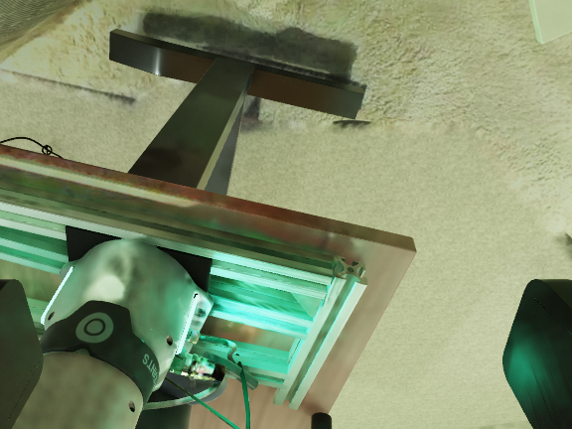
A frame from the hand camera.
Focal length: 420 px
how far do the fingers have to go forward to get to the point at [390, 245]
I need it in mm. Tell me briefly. 337 millimetres from the fingertips.
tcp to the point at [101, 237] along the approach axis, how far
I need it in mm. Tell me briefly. I'd say 338 millimetres.
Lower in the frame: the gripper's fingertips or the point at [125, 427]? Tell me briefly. The point at [125, 427] is lower in the frame.
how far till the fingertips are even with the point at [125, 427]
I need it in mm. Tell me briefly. Something like 164 millimetres.
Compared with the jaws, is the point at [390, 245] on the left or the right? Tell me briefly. Right.
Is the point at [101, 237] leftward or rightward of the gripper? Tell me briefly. Pretty sure it's left.
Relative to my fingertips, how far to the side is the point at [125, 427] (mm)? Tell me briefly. Probably 113 millimetres to the left.
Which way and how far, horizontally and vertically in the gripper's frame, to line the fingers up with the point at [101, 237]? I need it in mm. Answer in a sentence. The gripper should go 176 millimetres to the left and 182 millimetres down.
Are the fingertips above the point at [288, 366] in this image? Yes.
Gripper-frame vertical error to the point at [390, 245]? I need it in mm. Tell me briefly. Go 191 millimetres down.
